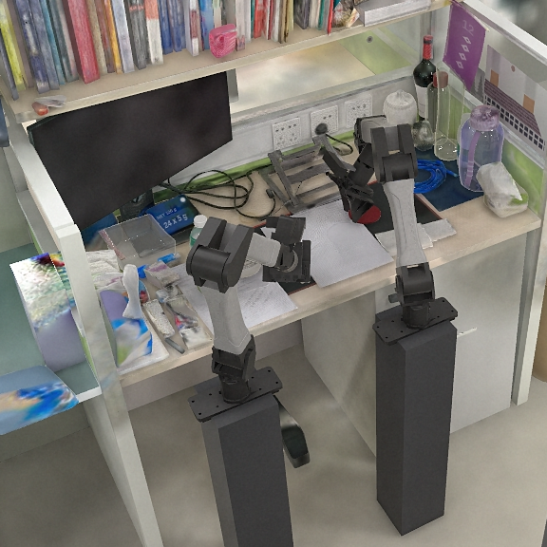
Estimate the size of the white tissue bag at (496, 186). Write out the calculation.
Physical size ~ 15.8 cm
Edges: (480, 167), (517, 212)
Size in pixels = sqrt((517 - 480)**2 + (212 - 167)**2) = 58 px
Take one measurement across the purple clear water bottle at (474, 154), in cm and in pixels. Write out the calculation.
Physical size ~ 11.2 cm
Edges: (459, 153), (501, 158)
Size in pixels = sqrt((501 - 459)**2 + (158 - 153)**2) = 42 px
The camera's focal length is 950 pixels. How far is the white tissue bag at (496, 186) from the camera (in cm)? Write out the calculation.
Depth = focal length * physical size / size in pixels = 950 * 15.8 / 58 = 258.8 cm
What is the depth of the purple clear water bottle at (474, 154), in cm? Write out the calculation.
Depth = focal length * physical size / size in pixels = 950 * 11.2 / 42 = 253.3 cm
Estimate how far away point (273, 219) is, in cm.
218.2
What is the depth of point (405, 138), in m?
2.171
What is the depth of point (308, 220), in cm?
252.5
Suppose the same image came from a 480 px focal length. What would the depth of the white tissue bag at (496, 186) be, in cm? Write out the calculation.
Depth = focal length * physical size / size in pixels = 480 * 15.8 / 58 = 130.8 cm
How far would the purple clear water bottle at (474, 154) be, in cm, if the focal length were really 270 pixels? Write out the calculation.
Depth = focal length * physical size / size in pixels = 270 * 11.2 / 42 = 72.0 cm
